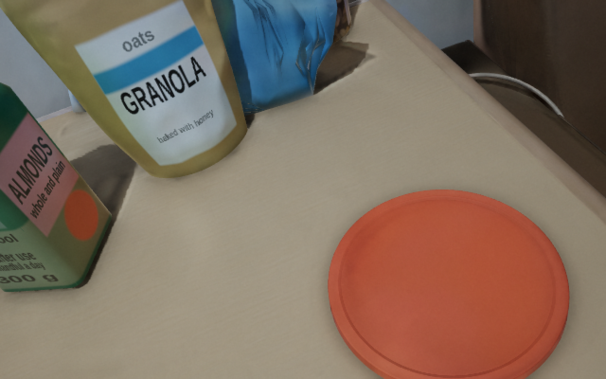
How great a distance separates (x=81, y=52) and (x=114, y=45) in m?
0.025

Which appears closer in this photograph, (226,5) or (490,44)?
(226,5)

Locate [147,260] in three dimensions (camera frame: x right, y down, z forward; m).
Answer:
(-0.131, 0.059, 0.421)

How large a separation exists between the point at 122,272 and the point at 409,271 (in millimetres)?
235

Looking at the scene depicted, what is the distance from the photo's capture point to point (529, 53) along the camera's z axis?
0.551 m

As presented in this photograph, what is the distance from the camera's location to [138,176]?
0.497 m

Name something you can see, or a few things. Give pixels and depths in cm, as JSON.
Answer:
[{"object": "orange round lid", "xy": [430, 280], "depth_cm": 34.3}]

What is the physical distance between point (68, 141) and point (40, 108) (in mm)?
101

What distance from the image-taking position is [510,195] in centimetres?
38.7

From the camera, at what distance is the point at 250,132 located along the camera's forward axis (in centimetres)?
50.7

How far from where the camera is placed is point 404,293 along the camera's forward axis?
0.341 meters

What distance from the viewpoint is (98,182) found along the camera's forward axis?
1.655 ft

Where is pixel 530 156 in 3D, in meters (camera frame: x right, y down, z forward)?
(0.185, -0.027, 0.408)

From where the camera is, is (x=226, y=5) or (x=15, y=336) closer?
(x=15, y=336)

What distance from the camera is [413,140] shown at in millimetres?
449

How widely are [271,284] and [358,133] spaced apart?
6.82 inches

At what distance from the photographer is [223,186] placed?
46.2 centimetres
